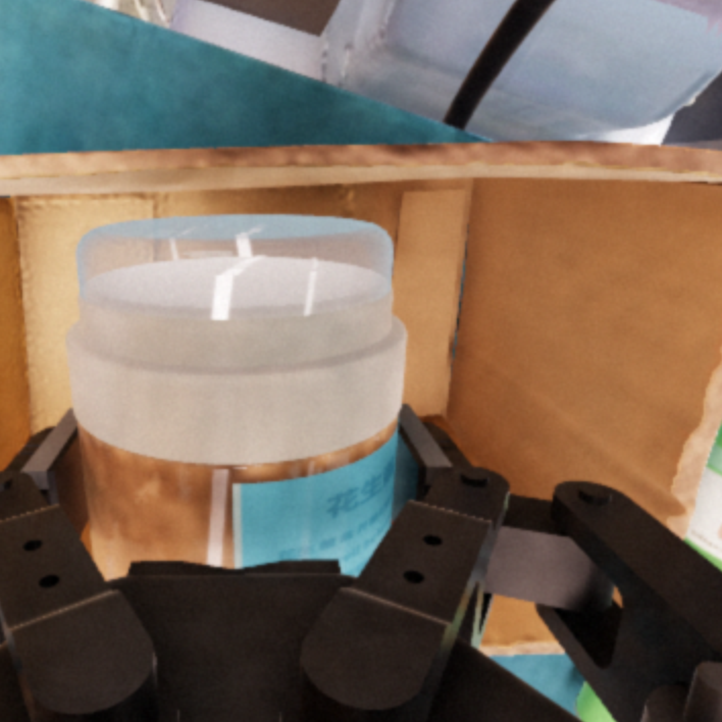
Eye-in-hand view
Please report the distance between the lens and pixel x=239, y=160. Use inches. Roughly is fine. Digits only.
5
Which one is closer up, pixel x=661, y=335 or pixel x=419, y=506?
pixel x=419, y=506
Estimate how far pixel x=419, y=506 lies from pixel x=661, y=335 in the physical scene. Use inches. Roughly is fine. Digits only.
5
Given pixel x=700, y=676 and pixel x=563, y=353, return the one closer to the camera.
pixel x=700, y=676
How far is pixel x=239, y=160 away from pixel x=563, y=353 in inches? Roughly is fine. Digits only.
6
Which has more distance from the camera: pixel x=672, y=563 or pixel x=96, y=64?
pixel x=96, y=64
